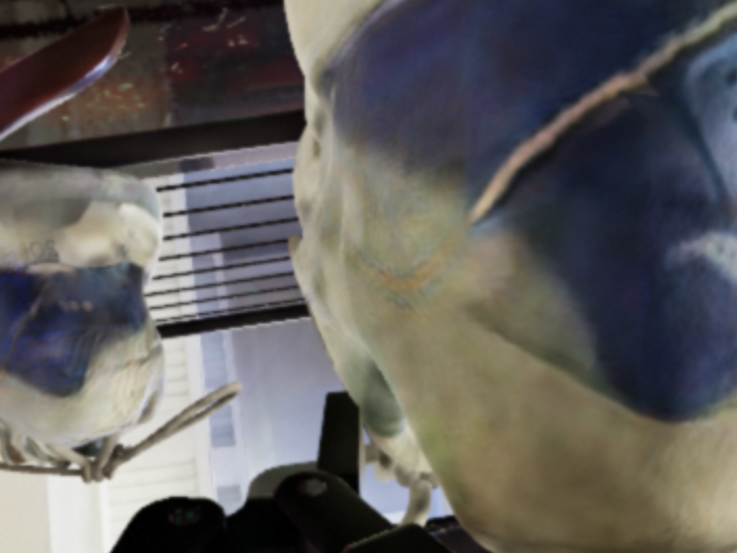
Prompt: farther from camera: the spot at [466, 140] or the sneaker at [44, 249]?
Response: Farther: the sneaker at [44, 249]

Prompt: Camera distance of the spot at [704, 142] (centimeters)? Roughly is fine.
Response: The camera is 8 centimetres from the spot at [704, 142].

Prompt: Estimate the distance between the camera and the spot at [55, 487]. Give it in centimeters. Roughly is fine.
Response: The camera is 127 centimetres from the spot at [55, 487].

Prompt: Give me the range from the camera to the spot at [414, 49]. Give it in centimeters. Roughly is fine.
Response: 10 centimetres.

